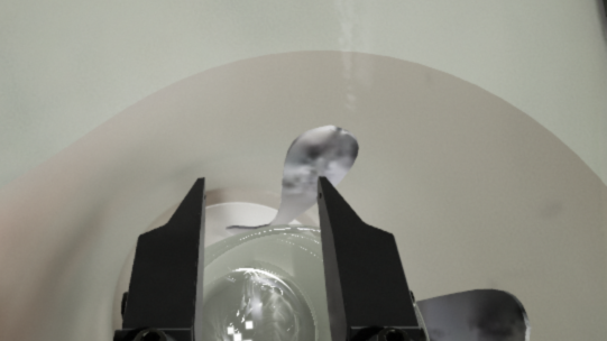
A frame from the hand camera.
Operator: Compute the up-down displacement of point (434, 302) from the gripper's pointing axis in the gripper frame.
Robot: Down by 5.5 centimeters
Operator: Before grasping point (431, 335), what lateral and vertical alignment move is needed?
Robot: Right by 5.4 centimeters and down by 6.5 centimeters
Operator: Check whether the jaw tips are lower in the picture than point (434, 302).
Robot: No
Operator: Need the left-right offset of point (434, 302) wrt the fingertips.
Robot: Right by 5.5 centimeters
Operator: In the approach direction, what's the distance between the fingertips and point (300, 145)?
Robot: 1.5 centimeters
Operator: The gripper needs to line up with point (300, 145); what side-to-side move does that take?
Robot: Right by 1.0 centimeters
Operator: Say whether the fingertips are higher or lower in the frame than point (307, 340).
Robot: Higher
